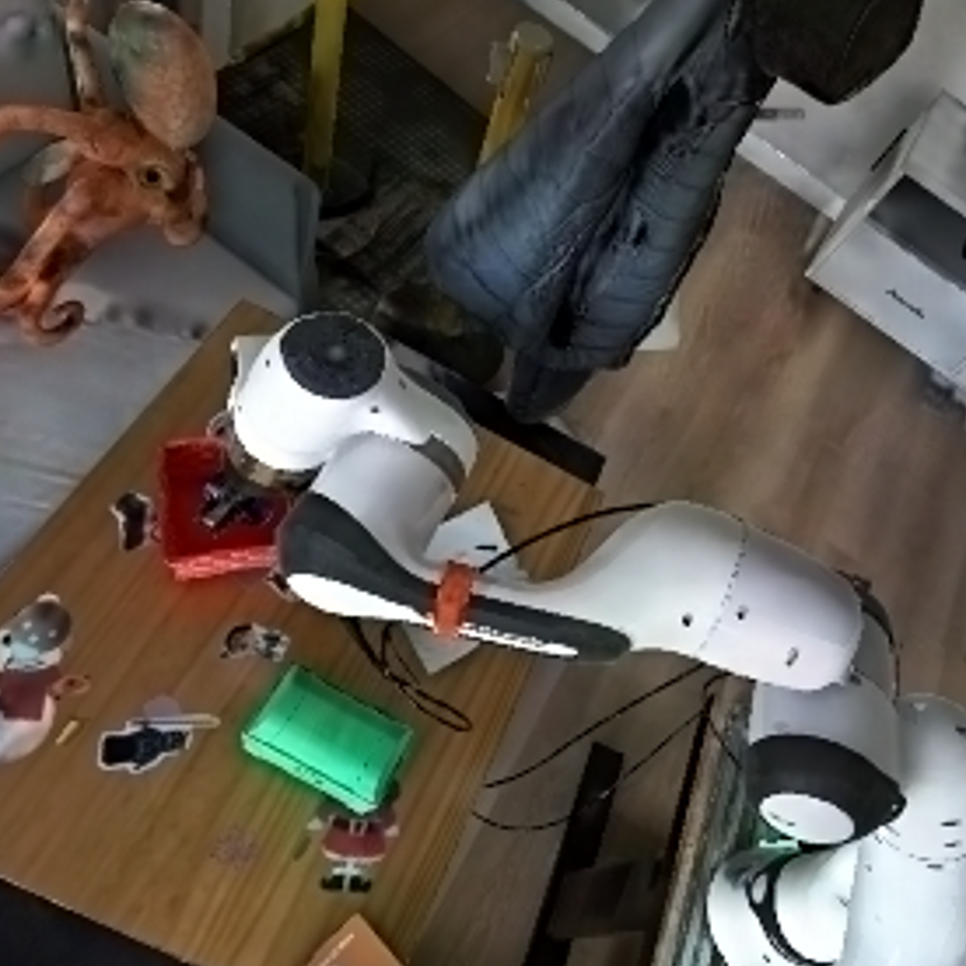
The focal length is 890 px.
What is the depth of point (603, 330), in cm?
144.9
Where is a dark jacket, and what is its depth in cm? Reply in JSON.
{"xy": [582, 285], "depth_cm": 136.5}
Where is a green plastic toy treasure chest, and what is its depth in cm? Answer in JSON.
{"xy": [330, 757], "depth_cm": 77.7}
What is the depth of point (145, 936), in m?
0.748
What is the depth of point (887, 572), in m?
2.445
